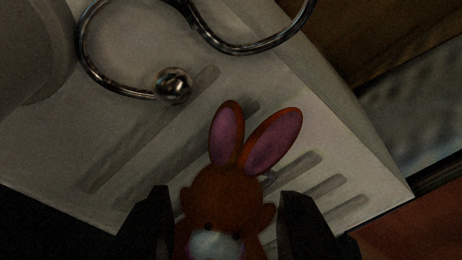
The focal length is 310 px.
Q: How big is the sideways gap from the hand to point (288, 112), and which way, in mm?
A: Estimate: 20 millimetres right.
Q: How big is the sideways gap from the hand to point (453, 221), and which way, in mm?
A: Estimate: 109 millimetres right.
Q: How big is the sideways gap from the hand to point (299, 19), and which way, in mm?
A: Estimate: 21 millimetres right.
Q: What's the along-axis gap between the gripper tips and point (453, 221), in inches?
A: 0.7 inches in the pointing direction.
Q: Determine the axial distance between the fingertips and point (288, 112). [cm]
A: Approx. 0.6 centimetres.
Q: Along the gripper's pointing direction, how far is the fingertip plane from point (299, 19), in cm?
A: Around 1.5 centimetres to go.
